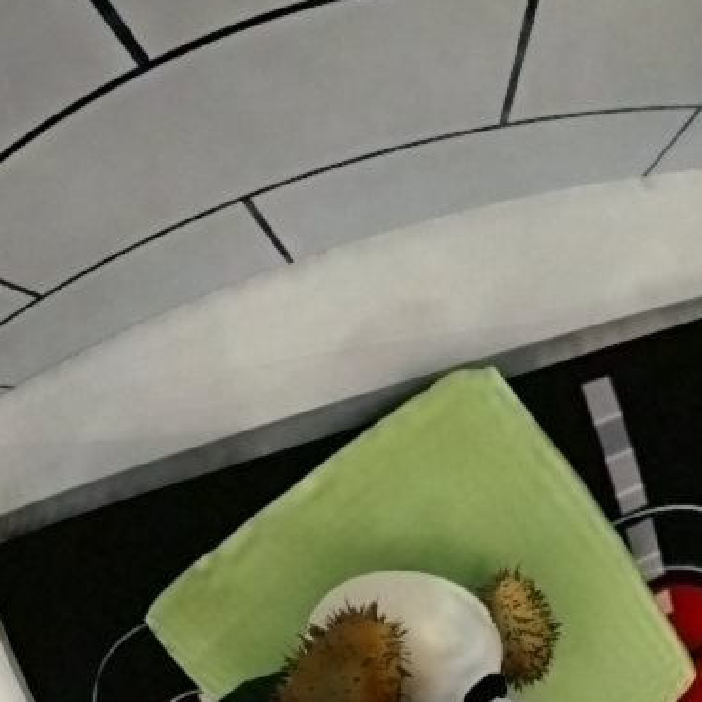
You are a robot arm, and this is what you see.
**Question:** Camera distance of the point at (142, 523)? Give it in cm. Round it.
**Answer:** 11

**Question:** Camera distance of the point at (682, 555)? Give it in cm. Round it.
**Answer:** 9

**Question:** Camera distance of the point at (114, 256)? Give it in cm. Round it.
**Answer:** 9

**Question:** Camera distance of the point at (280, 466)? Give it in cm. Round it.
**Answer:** 10

